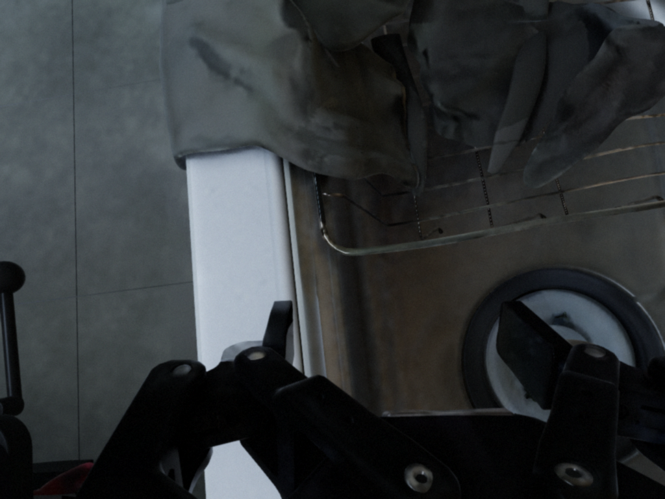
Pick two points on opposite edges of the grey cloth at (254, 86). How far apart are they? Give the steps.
Physical span ≈ 18.1 cm
Edge pixels: (160, 79), (405, 98)
Span in the image = √((405 - 160)² + (98 - 79)²) = 246 px
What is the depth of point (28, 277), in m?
1.179
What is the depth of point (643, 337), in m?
0.411
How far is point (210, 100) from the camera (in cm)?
24.8
